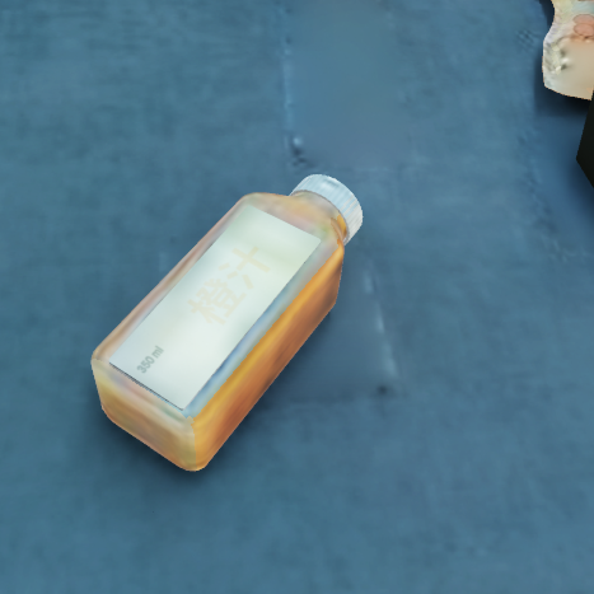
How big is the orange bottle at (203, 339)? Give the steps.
Actual size ≈ 14.8 cm
Edge pixels: (129, 433), (319, 195)
Apparent size = sqrt((319 - 129)^2 + (433 - 195)^2) = 305 px
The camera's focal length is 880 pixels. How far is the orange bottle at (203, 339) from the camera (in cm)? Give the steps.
Distance = focal length * actual size / apparent size = 880 * 14.8 / 305 = 42.7 cm
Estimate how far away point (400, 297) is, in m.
0.47
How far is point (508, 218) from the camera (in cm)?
50.5
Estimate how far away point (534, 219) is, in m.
0.51
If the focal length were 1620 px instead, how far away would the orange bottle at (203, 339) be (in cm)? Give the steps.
Distance = focal length * actual size / apparent size = 1620 * 14.8 / 305 = 78.6 cm
